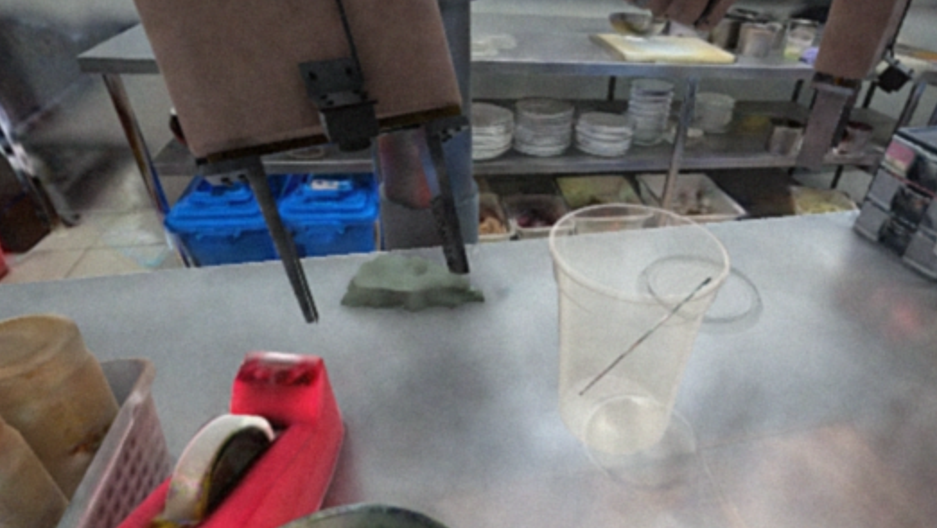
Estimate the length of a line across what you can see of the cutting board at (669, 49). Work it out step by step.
Physical span ≈ 45.1 cm
Edge pixels: (597, 47), (726, 51)
Apparent span = √((726 − 597)² + (51 − 47)²) = 129 px
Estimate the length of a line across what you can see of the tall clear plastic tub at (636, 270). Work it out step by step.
Physical span ≈ 21.1 cm
Edge pixels: (567, 429), (657, 208)
Apparent span = √((657 − 567)² + (429 − 208)²) = 239 px
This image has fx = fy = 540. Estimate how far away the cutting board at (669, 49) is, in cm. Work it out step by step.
Depth = focal length × physical span / apparent span = 540 × 45.1 / 129 = 188.8 cm
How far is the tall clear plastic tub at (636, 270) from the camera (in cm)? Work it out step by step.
Depth = focal length × physical span / apparent span = 540 × 21.1 / 239 = 47.7 cm
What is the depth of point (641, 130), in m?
2.047
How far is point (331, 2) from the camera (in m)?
0.281
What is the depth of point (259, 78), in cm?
26.8
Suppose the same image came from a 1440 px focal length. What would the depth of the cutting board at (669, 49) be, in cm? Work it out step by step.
Depth = focal length × physical span / apparent span = 1440 × 45.1 / 129 = 503.4 cm
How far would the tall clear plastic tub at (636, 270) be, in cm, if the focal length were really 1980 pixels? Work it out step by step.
Depth = focal length × physical span / apparent span = 1980 × 21.1 / 239 = 174.8 cm
